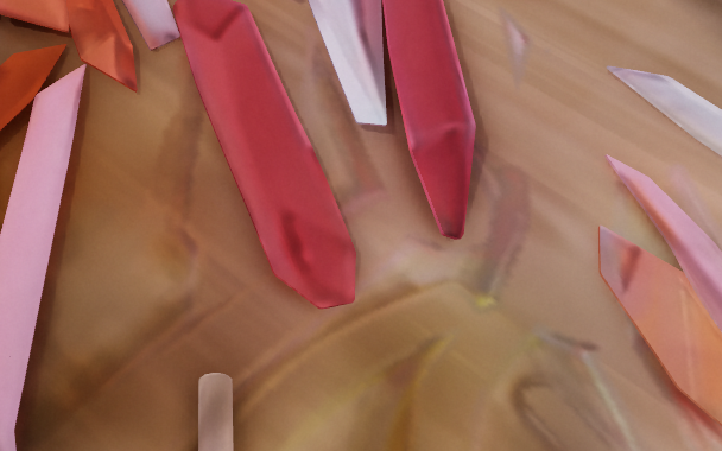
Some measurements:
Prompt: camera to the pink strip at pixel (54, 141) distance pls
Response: It's roughly 160mm from the lens.

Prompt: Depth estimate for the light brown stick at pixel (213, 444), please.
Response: About 128mm from the camera.

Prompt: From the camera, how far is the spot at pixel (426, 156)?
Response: 173mm or so.

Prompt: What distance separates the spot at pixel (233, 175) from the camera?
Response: The spot at pixel (233, 175) sits about 165mm away.

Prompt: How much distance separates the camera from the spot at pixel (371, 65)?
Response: It's roughly 188mm from the lens.

